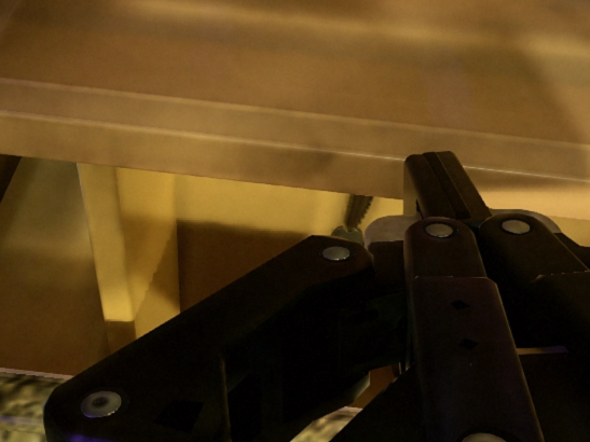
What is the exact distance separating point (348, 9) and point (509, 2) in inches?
2.12

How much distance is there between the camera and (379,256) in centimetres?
12.9

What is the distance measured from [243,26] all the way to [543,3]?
99 millimetres

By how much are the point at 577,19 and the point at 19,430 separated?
23.0cm

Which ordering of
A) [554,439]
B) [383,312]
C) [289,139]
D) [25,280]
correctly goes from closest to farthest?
[554,439]
[383,312]
[289,139]
[25,280]

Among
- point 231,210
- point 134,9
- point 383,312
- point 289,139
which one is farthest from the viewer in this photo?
point 231,210

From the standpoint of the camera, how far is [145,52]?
20.4cm

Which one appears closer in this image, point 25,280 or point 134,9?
point 134,9

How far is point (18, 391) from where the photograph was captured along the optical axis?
10.20 inches

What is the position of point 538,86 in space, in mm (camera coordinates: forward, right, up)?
(210, 69, 38)

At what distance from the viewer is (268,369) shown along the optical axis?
0.350 ft

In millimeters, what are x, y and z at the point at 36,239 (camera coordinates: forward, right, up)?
(371, -132, -10)

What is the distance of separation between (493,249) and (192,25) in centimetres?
12.9

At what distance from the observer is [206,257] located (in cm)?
43.0

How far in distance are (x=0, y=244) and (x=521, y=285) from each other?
31.6 centimetres

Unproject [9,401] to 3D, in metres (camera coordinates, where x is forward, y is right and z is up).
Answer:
(0.256, -0.101, -0.064)

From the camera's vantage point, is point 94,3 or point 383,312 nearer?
point 383,312

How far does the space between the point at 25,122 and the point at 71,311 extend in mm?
174

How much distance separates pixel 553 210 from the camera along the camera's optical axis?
20.0cm

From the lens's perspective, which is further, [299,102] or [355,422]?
[299,102]

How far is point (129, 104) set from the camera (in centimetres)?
19.1

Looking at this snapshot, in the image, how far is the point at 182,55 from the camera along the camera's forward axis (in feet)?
0.672

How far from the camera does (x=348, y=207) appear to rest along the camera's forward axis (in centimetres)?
38.3
